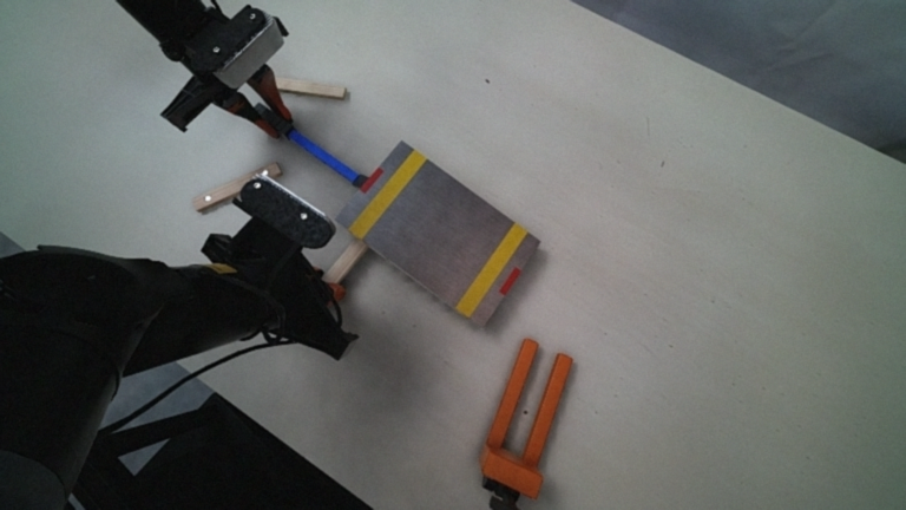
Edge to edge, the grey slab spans 12.1 centimetres.
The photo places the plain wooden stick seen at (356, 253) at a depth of 38.4 centimetres.
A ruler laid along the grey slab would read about 20.0 centimetres.
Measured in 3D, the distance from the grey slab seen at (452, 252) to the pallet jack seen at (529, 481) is 23.4 centimetres.
